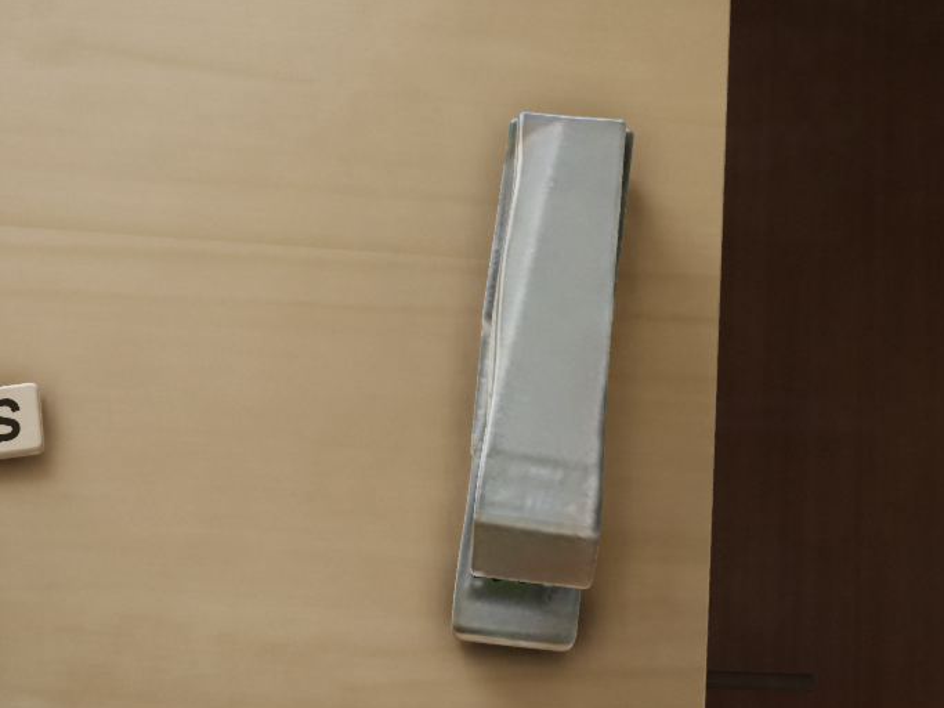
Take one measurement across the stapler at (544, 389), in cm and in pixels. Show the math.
True size ≈ 13.7 cm
Opposite edges: (518, 646), (572, 116)
Size in pixels = √((572 - 518)² + (646 - 116)²) = 533 px
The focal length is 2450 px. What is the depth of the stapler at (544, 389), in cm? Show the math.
Distance = focal length × true size / size in pixels = 2450 × 13.7 / 533 = 63.0 cm
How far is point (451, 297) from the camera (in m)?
0.662
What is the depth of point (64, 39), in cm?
68.3
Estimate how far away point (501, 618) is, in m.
0.620
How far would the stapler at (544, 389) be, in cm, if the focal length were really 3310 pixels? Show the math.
Distance = focal length × true size / size in pixels = 3310 × 13.7 / 533 = 85.1 cm
